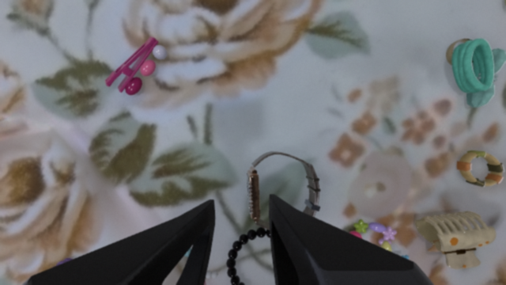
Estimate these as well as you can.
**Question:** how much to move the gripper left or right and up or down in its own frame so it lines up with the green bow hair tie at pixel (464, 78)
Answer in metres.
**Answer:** It's 0.164 metres right and 0.067 metres up in the gripper's frame.

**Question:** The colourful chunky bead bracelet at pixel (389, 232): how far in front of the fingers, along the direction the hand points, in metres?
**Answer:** Looks like 0.037 metres.

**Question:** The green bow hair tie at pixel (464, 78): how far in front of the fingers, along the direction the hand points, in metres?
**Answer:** Looks like 0.063 metres.

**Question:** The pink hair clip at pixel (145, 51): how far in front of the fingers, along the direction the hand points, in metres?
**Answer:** Looks like 0.074 metres.

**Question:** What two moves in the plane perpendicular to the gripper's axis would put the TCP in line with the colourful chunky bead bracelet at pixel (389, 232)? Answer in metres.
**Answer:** In the tool frame, pointing the fingers straight at the colourful chunky bead bracelet at pixel (389, 232) calls for a shift of 0.114 metres right and 0.049 metres down.

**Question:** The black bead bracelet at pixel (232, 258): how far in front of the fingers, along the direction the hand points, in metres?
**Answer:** Looks like 0.031 metres.

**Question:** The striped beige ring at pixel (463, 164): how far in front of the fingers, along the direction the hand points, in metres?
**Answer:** Looks like 0.052 metres.

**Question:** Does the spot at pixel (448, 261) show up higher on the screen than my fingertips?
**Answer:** No.

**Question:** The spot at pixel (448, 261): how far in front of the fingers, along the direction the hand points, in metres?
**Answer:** Looks like 0.022 metres.

